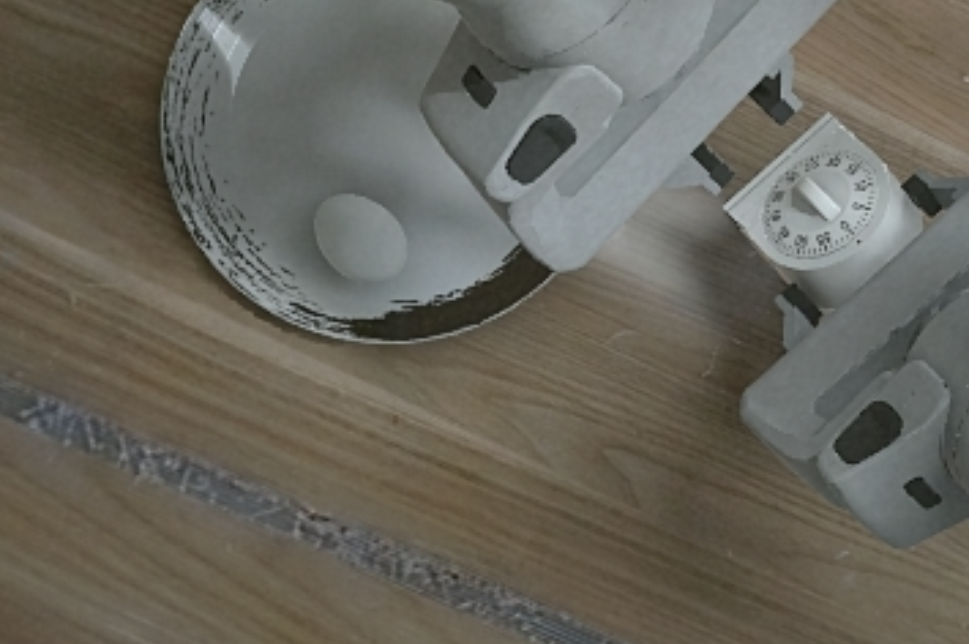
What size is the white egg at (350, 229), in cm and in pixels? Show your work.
True size ≈ 5.8 cm
Edge pixels: (323, 202), (396, 275)
Size in pixels = √((396 − 323)² + (275 − 202)²) = 103 px
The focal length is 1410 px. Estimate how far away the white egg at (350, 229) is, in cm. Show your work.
Depth = focal length × true size ÷ size in pixels = 1410 × 5.8 ÷ 103 = 79.4 cm
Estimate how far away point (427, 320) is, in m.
0.800
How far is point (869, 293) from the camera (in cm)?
67.5
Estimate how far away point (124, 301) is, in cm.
79.1
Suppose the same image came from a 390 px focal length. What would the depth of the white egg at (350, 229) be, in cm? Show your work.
Depth = focal length × true size ÷ size in pixels = 390 × 5.8 ÷ 103 = 22.0 cm
